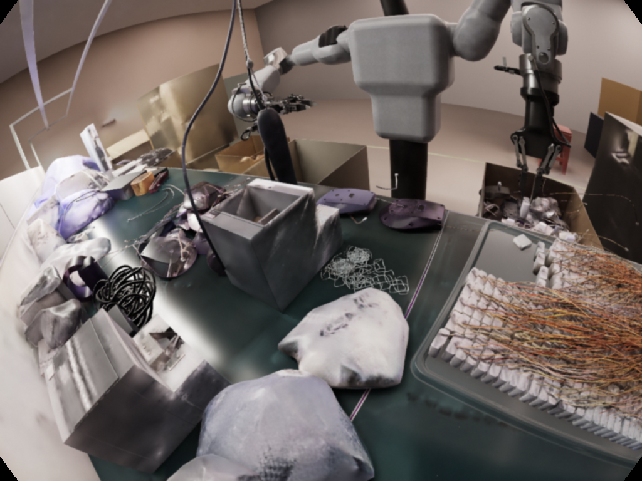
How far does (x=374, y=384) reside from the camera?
0.858 ft

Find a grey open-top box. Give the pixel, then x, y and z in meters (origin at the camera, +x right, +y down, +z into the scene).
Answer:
(297, 234), at (-0.033, -0.008, 0.377)

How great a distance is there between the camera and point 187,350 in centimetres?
27.0

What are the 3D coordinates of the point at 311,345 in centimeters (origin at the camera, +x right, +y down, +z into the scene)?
(-1.1, 12.6, 30.2)

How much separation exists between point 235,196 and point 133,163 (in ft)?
5.02

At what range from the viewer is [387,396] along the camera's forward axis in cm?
27.0

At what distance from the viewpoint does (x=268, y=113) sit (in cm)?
44.5

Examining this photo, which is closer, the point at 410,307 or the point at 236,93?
the point at 410,307

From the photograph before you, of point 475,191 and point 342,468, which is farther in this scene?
point 475,191

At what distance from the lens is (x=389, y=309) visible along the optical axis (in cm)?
33.0

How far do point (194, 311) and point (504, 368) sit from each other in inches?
18.58

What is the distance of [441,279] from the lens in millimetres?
394

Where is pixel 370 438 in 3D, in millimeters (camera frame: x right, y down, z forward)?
(54, 218, 234)

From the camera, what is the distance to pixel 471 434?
20.8cm

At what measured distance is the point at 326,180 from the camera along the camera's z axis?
3.311 ft

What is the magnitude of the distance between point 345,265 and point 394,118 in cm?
50.9

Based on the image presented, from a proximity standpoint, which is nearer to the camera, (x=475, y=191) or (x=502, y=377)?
(x=502, y=377)

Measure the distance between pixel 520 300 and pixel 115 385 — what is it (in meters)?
0.48
